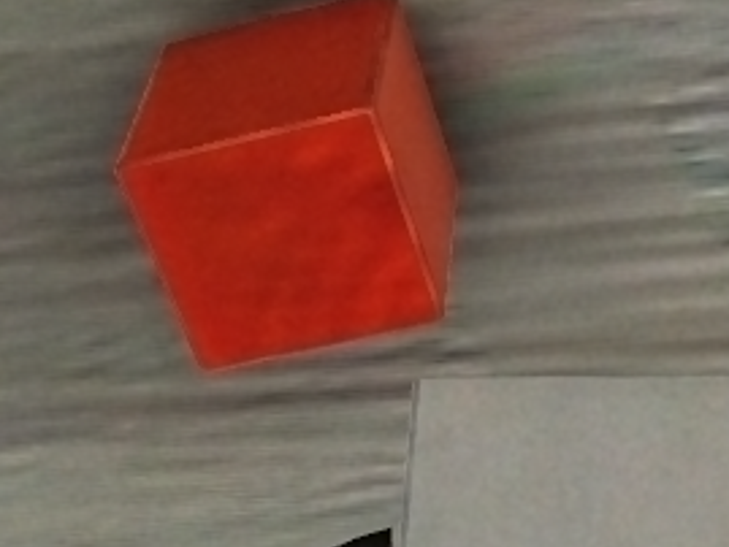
1. What depth does the camera see the red cube at (x=277, y=174) at? Reply in plain English.
From the viewpoint of this photo, the red cube at (x=277, y=174) is 21.2 centimeters away.
2. At what distance from the camera does the point at (x=310, y=174) appear? Reply in plain English.
The distance from the camera to the point at (x=310, y=174) is 21.1 centimeters.
3. Camera-wise, the point at (x=440, y=391) or the point at (x=288, y=207), which is closer? Reply in plain English.
The nearer to the camera, of the point at (x=440, y=391) and the point at (x=288, y=207), is the point at (x=440, y=391).
4. I want to know how far the point at (x=418, y=266) is from the camera. Reply in plain English.
The point at (x=418, y=266) appears at a camera distance of 21.6 centimeters.
5. Find the distance between the point at (x=199, y=199) and the camera. Reply in plain English.
The range from the camera to the point at (x=199, y=199) is 21.4 centimeters.
6. Depth reading at the point at (x=44, y=47)? Reply in plain English.
Relative to the camera, the point at (x=44, y=47) sits at a depth of 24.0 centimeters.
